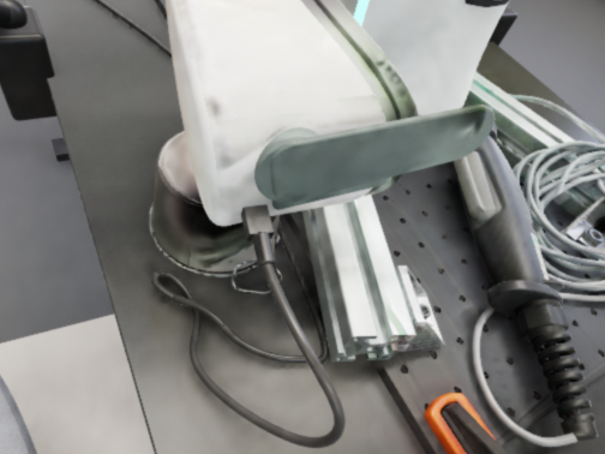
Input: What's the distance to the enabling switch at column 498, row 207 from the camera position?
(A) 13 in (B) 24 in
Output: A
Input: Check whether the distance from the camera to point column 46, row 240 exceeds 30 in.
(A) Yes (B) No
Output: A
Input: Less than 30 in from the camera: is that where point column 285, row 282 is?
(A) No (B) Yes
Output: B
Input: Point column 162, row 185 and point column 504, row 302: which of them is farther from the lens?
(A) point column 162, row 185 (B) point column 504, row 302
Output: B
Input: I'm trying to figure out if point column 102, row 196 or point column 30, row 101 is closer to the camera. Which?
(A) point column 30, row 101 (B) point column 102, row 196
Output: B
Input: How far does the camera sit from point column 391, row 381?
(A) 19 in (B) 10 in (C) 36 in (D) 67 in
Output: B
